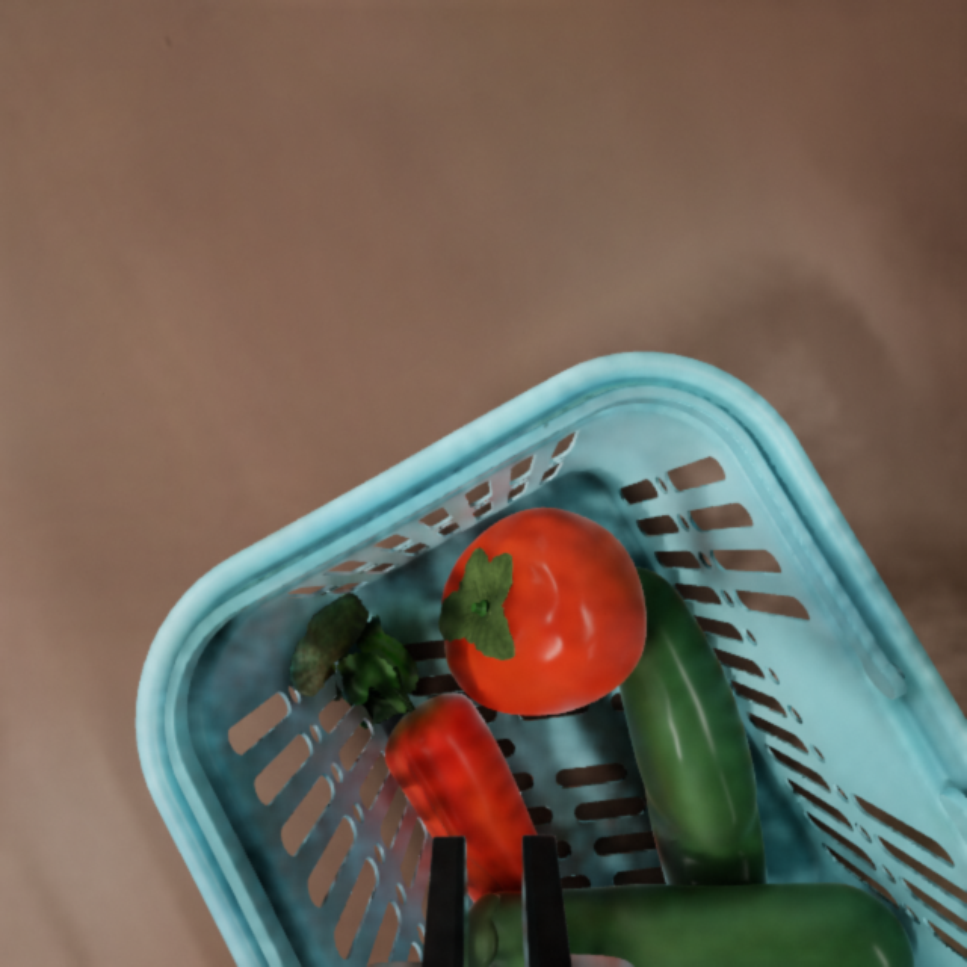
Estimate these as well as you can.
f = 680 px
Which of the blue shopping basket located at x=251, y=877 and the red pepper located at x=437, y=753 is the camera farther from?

the red pepper

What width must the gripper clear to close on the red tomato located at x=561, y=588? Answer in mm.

approximately 84 millimetres

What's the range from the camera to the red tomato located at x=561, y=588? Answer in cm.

approximately 24.5 centimetres

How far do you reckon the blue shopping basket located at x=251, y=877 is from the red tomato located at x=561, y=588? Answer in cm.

approximately 12.9 centimetres

